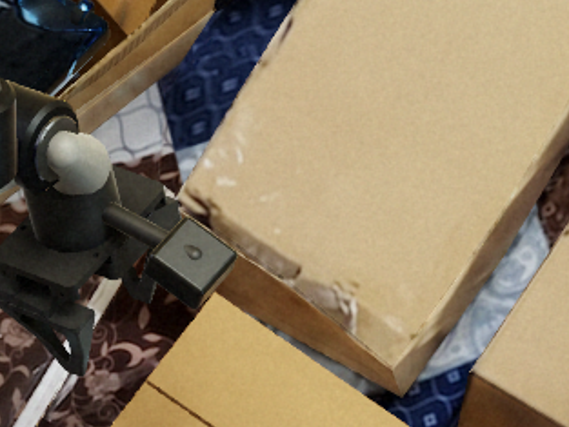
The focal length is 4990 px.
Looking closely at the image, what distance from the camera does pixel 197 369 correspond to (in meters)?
3.23

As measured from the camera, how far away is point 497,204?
328.4 centimetres

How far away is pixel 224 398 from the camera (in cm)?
322.5

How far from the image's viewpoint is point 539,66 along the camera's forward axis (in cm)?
331.9

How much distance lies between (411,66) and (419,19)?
0.03 m

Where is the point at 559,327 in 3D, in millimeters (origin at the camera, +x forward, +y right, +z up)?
(3255, 179, -75)

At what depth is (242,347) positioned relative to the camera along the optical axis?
3237 millimetres

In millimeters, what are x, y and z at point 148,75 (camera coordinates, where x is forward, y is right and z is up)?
(3361, -92, 93)

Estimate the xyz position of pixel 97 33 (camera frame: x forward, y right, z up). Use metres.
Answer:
(3.366, -0.126, 0.121)

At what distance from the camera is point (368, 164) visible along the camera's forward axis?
3.29 metres

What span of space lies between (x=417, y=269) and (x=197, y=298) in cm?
26.8

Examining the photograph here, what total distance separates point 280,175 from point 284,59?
8.3 centimetres

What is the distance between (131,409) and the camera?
3.22 m

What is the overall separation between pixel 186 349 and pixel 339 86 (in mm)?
213

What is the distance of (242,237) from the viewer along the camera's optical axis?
10.723 feet

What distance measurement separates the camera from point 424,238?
3273mm
